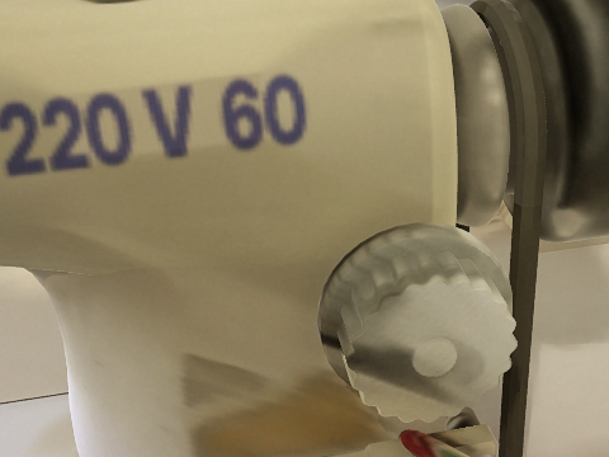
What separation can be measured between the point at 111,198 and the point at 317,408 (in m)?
0.100

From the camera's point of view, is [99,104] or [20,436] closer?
[99,104]

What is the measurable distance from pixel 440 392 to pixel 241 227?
78 mm

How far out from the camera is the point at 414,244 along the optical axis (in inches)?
10.18

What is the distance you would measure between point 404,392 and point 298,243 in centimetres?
5.5

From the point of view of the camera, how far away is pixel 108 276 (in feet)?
0.889

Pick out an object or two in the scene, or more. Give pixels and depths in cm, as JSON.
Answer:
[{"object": "stitch length dial", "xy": [438, 337], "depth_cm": 25.3}]

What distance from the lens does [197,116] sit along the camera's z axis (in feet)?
0.819

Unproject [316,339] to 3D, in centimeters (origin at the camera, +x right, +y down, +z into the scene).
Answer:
(0.4, 3.6, 28.5)

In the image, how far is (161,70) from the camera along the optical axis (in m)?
0.246

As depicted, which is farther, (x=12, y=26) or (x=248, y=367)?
(x=248, y=367)

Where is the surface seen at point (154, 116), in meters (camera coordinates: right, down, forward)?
(-0.042, -0.031, 0.248)

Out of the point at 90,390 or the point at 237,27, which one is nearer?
the point at 237,27

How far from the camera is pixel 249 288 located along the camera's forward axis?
10.82 inches

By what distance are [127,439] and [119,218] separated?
8.5cm

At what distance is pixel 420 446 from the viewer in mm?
279

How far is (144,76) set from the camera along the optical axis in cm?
24.6

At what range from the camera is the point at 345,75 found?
25.2 cm
